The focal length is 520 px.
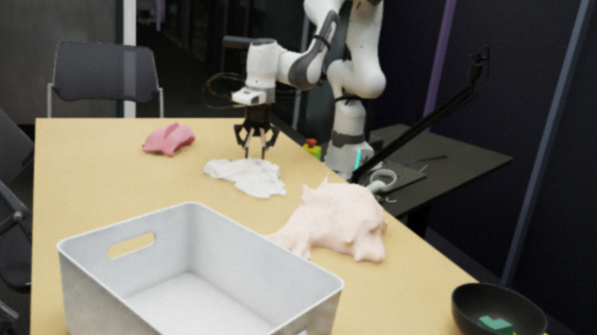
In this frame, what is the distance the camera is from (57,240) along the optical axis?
112.5 cm

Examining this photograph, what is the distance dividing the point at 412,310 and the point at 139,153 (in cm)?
105.4

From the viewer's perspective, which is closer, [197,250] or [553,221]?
[197,250]

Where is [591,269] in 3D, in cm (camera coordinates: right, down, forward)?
(148.7, 51.7, 261.6)

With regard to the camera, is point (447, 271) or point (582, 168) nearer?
point (447, 271)

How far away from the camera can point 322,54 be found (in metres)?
1.50

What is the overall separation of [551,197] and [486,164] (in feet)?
2.58

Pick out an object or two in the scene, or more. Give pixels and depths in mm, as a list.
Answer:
- white grey towel (251, 174): 1573 mm
- controller (374, 189): 1769 mm
- pink cloth (171, 140): 1686 mm
- chair (74, 77): 2533 mm
- peach cloth (347, 232): 1210 mm

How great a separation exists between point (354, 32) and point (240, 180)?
2.125ft

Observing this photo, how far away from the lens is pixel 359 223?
4.008 ft

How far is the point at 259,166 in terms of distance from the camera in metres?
1.59

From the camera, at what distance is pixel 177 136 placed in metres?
1.70

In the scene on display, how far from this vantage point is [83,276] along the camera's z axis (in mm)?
762

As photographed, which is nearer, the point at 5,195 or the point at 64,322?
the point at 64,322

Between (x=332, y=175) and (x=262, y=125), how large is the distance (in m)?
0.32

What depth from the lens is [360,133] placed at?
1.87 meters

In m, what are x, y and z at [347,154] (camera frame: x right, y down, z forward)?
(0.177, -0.048, 1.872)

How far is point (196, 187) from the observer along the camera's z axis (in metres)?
1.49
